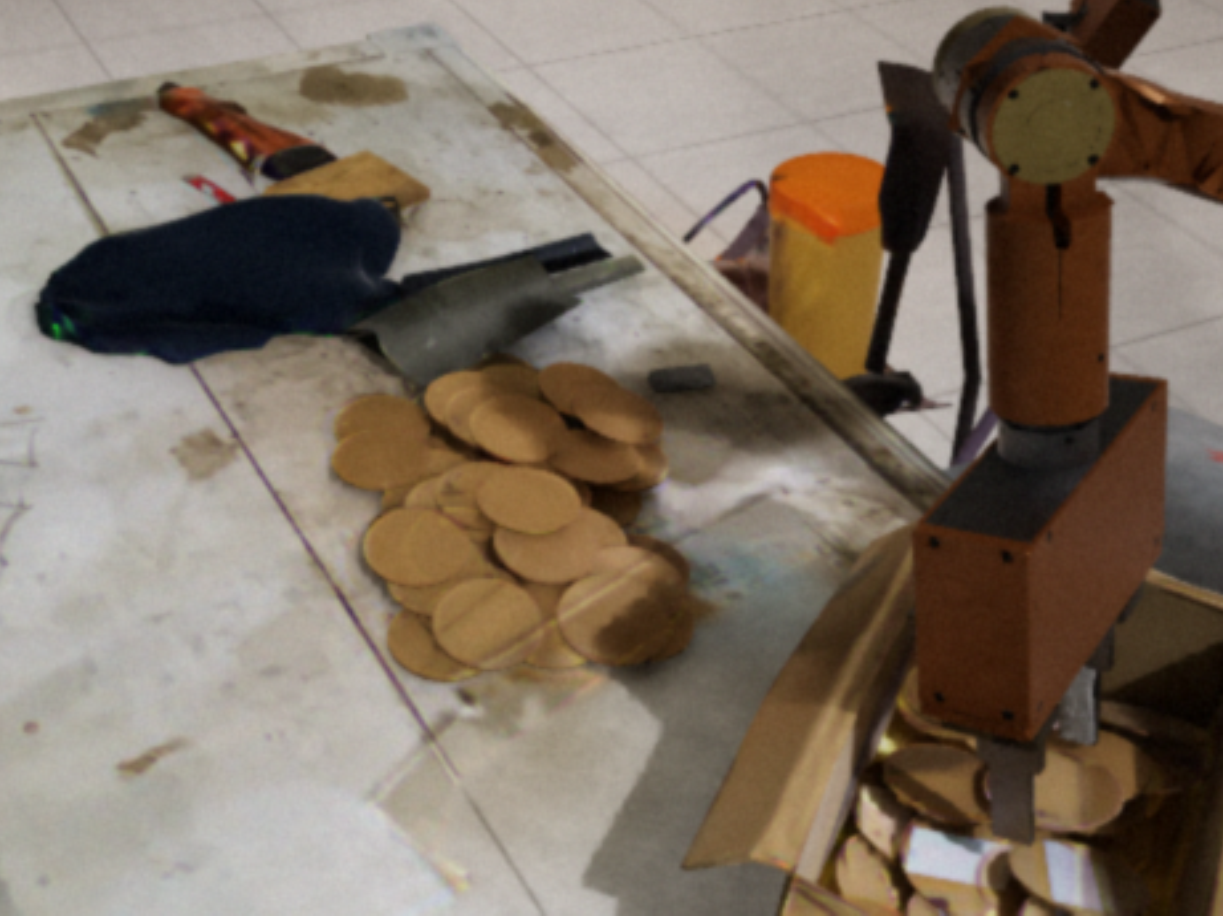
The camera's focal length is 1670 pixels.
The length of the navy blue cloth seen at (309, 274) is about 24.9 cm.
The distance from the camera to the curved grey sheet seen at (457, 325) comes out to 104.2 cm.
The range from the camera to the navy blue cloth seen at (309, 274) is 106.1 cm.
